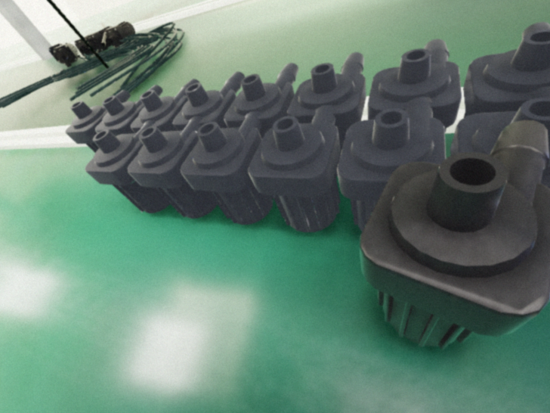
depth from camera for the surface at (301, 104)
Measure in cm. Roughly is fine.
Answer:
15
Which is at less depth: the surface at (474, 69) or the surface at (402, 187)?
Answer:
surface at (402, 187)
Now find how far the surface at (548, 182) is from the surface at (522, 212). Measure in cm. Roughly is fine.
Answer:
4
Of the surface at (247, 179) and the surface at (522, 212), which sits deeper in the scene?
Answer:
surface at (247, 179)
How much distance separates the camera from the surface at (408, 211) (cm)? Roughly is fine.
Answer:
7
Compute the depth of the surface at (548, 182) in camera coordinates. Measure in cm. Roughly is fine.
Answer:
9
